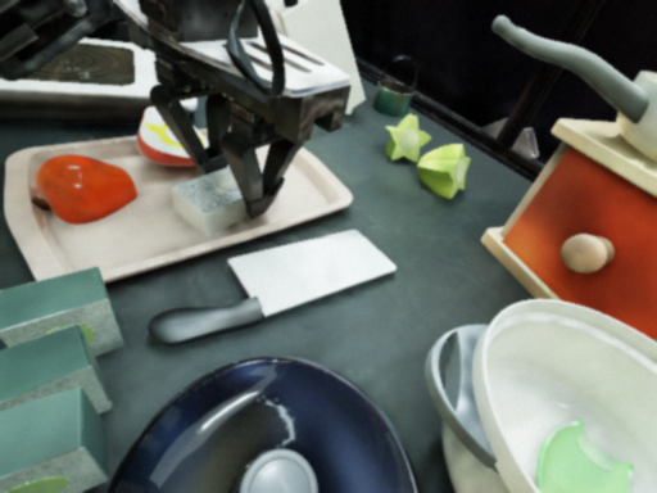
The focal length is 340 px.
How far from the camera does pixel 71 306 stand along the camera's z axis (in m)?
0.138

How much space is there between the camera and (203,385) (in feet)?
0.498

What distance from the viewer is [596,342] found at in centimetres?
17.2

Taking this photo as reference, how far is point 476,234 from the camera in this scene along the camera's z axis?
12.11 inches

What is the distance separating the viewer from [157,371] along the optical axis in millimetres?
163

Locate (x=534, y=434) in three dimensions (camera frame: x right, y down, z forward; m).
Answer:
(0.106, 0.097, 0.175)

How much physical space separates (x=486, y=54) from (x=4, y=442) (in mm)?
556

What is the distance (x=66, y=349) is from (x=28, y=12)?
0.359 feet

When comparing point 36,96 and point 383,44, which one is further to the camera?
point 383,44

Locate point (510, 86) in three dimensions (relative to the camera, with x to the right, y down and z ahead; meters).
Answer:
(0.232, -0.204, 0.434)

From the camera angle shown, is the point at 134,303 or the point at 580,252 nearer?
the point at 134,303

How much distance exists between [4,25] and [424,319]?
0.743 feet

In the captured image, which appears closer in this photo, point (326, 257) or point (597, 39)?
point (326, 257)

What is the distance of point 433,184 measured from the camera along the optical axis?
347mm

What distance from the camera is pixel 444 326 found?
220mm

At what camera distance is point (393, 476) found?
0.456 feet

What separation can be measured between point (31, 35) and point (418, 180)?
0.320m
